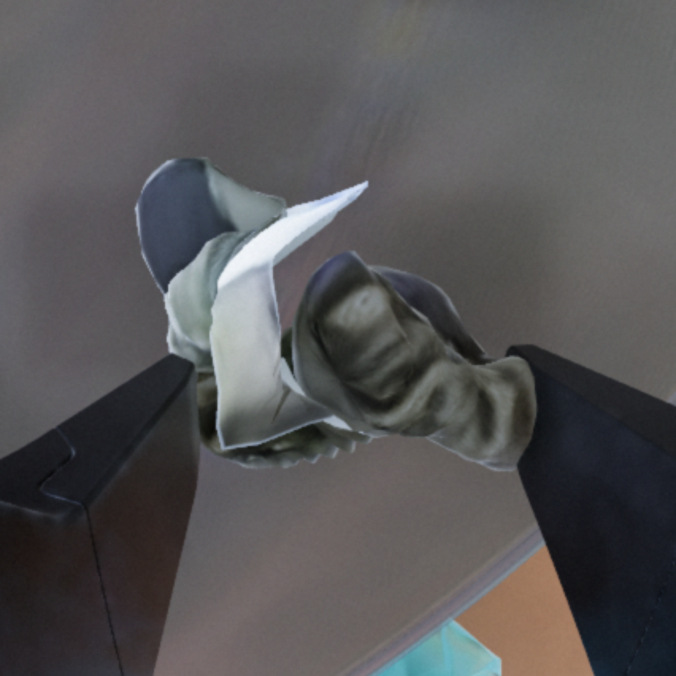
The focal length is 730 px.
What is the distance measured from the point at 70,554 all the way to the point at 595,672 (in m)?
0.066

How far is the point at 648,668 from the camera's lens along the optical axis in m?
0.072

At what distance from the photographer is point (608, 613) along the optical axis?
3.20 inches

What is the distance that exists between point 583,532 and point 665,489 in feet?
0.065

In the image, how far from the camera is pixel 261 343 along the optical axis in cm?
7.5

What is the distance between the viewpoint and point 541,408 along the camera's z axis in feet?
0.321

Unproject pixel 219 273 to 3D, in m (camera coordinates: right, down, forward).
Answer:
(-0.014, -0.008, 0.086)

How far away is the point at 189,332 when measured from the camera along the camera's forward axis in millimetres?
94

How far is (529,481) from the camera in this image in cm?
10.3

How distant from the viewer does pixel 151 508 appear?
0.080 metres

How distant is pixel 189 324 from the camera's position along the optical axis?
0.093 m

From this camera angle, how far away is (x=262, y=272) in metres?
0.075

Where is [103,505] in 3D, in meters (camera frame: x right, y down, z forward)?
(-0.022, 0.016, 0.065)

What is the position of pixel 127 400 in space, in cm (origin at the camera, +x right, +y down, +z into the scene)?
(-2.5, 0.8, 8.6)
